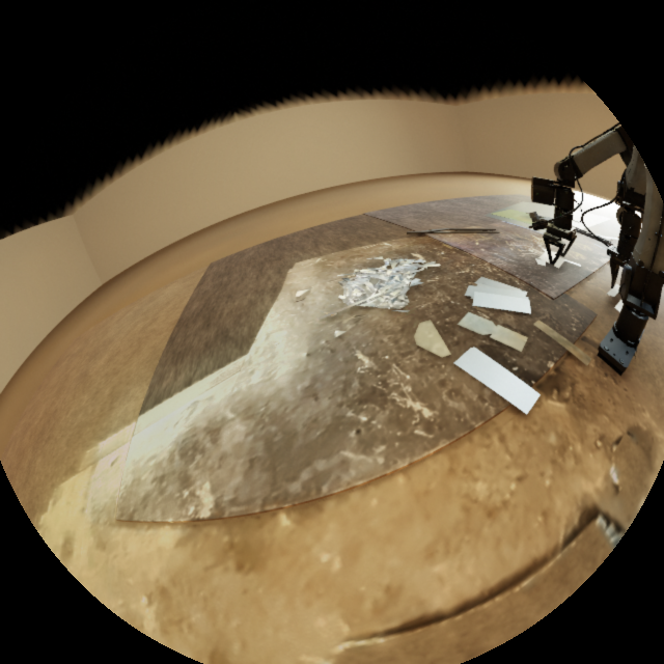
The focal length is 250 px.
In terms of distance to the camera, between the point at (557, 189) and the narrow beige strip at pixel (579, 353) the larger belongs to the point at (557, 189).
Between the point at (411, 266) and the grey rectangular plate at pixel (498, 379), the greater distance from the camera belongs to the point at (411, 266).
The distance from the camera to the point at (502, 331) comes out to 13.5 inches.
In this image, the depth of the point at (571, 228) is roughly 15.1 inches.
The depth of the point at (350, 292) is 21.5 inches.
The point at (432, 336) is at a depth of 14.8 inches.
